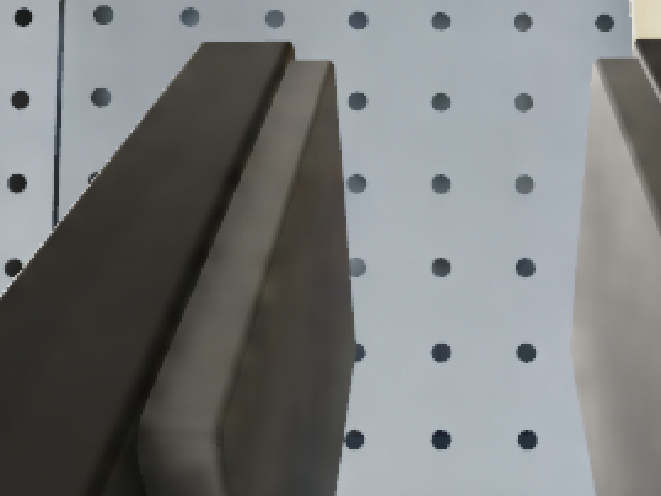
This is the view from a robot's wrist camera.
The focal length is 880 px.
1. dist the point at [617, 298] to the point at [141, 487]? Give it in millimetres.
30
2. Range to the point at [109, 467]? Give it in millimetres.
30
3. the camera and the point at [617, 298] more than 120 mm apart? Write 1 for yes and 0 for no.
0
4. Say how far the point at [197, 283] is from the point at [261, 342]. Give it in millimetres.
4
